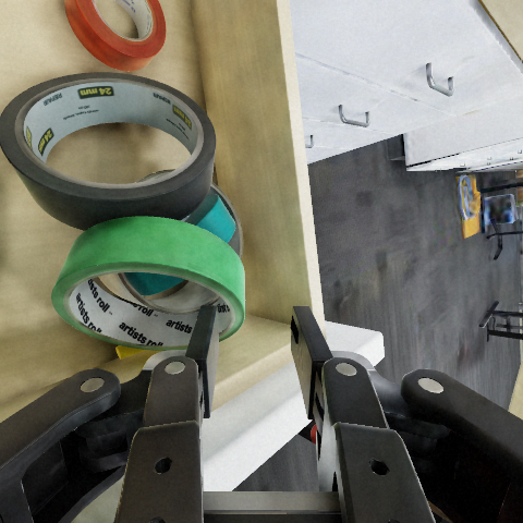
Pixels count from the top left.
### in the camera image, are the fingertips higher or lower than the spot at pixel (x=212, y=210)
Lower

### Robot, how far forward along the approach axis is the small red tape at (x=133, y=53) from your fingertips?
Roughly 0.092 m

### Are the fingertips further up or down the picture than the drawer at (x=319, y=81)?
Down

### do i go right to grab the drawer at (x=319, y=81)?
Yes

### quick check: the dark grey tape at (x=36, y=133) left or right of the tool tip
Left

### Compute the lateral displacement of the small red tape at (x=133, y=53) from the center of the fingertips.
0.070 m to the left

